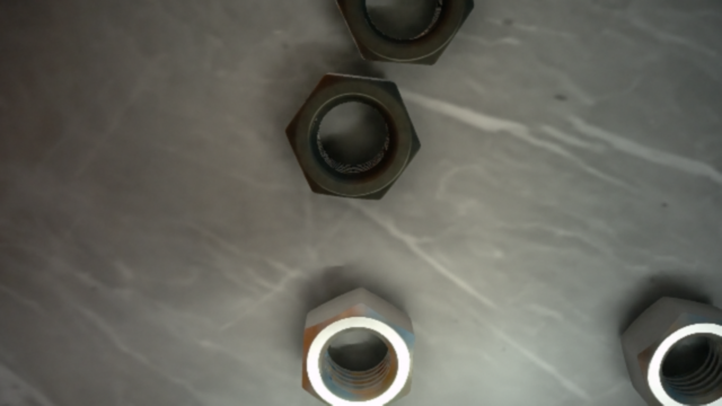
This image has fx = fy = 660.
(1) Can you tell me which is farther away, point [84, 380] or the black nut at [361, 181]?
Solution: Point [84, 380].
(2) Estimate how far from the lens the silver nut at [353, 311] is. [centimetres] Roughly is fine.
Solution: 14 centimetres.
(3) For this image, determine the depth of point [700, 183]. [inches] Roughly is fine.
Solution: 6 inches.
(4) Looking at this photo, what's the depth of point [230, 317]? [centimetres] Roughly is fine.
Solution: 15 centimetres.
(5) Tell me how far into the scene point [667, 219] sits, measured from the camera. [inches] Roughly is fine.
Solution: 6 inches.
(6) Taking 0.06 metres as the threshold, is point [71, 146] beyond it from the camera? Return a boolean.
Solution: True
